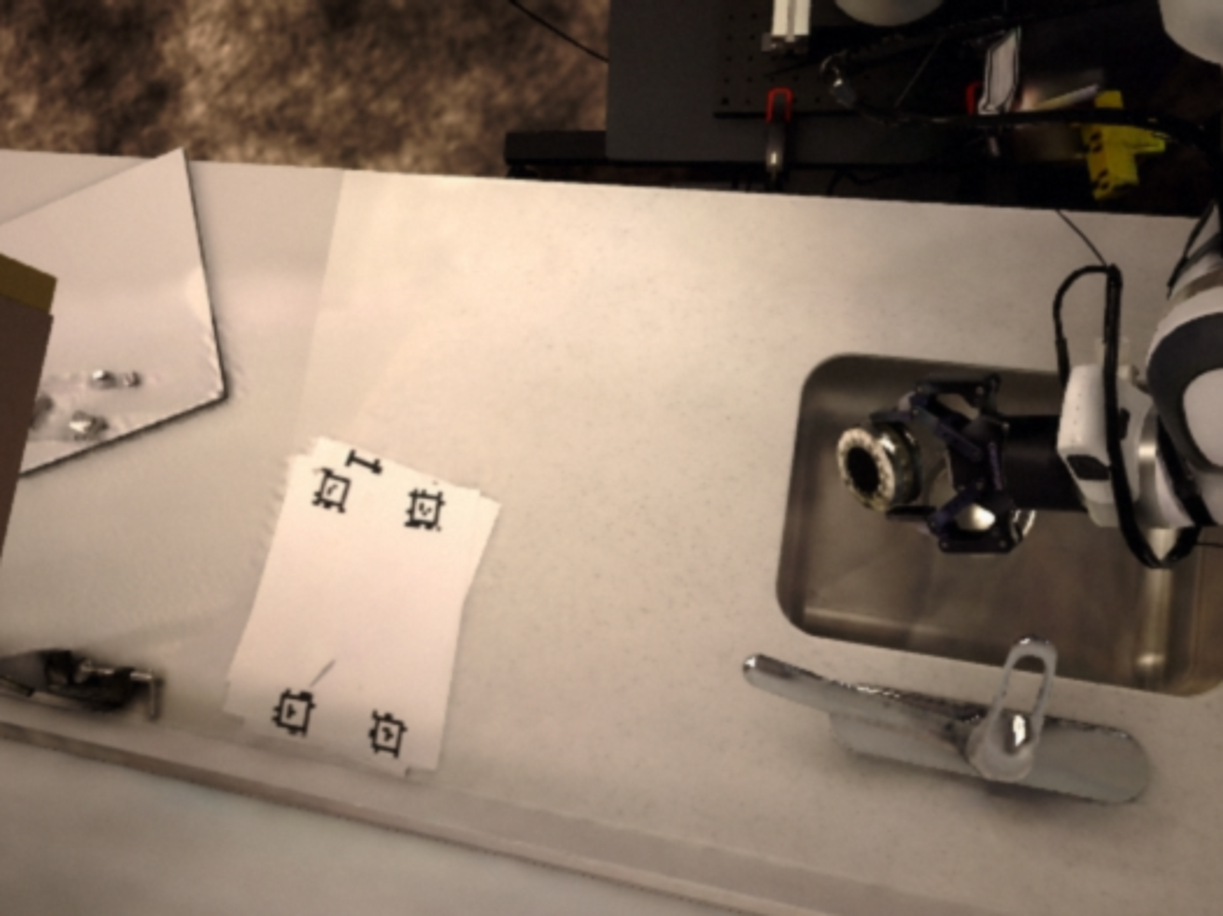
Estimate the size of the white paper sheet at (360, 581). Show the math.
Physical size ≈ 27.6 cm
Edge pixels: (328, 747), (382, 475)
Size in the image = √((382 − 328)² + (747 − 475)²) = 277 px
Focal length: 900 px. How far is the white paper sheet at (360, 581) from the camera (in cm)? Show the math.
Distance from the camera = focal length × physical size / size in the image = 900 × 27.6 / 277 = 89.7 cm
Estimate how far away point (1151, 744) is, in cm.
74.9
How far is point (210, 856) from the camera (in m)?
0.653
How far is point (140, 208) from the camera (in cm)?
102.3
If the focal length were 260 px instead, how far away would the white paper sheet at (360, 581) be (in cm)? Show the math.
Distance from the camera = focal length × physical size / size in the image = 260 × 27.6 / 277 = 25.9 cm
